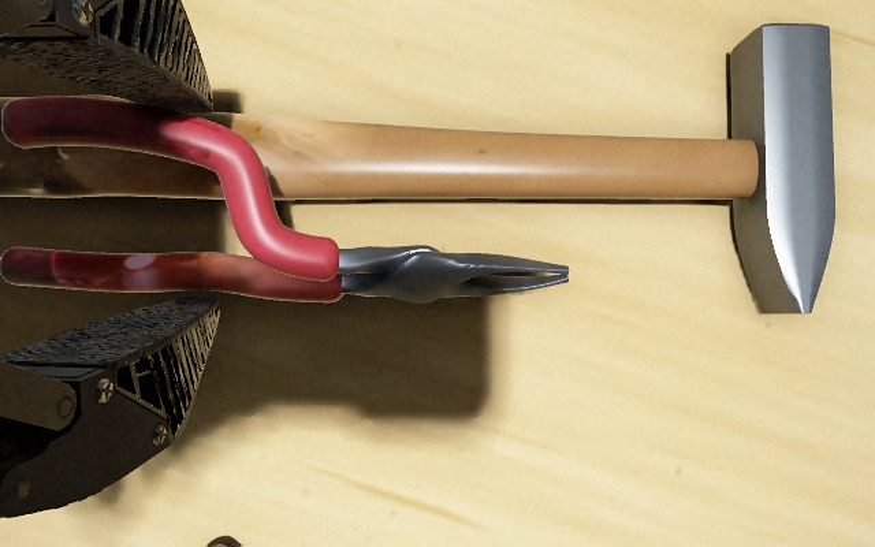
Required end-effector translation to the hammer at [785, 267]?
Answer: right 184 millimetres; down 20 millimetres; forward 23 millimetres
Move the end effector until it points at the point at [759, 330] — how far in each direction, sideways and vertical?
Answer: right 185 millimetres; down 45 millimetres
Sideways and up-down adjustment to point the claw at the point at [71, 216]?
Answer: left 61 millimetres; down 4 millimetres
Along the gripper's axis, how far is the point at [759, 330] ahead of the jaws?
Answer: 42 millimetres
What lateral and vertical jog brings the TCP onto the line toward the point at [490, 339]?
Answer: right 88 millimetres; down 47 millimetres
Is the point at [490, 339] still farther away than 49 millimetres along the line the tool tip is pointing?
Answer: no
